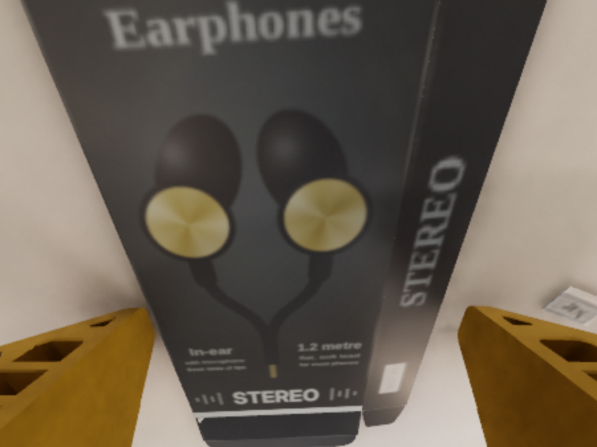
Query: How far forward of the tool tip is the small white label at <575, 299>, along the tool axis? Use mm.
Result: 8 millimetres
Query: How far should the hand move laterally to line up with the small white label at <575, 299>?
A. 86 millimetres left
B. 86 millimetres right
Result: B. 86 millimetres right
